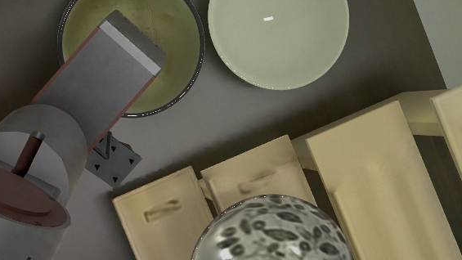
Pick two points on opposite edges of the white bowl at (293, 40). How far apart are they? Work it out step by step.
Physical size ≈ 11.3 cm
Edges: (207, 17), (348, 17)
Size in the image = 348 − 207 = 141 px
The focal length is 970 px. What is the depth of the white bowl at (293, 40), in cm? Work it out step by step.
Distance from the camera = focal length × physical size / size in the image = 970 × 11.3 / 141 = 77.7 cm
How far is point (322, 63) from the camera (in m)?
0.783
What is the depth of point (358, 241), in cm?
65.2
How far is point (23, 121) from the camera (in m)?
0.474
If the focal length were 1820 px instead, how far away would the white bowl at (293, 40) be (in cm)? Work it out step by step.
Distance from the camera = focal length × physical size / size in the image = 1820 × 11.3 / 141 = 145.9 cm
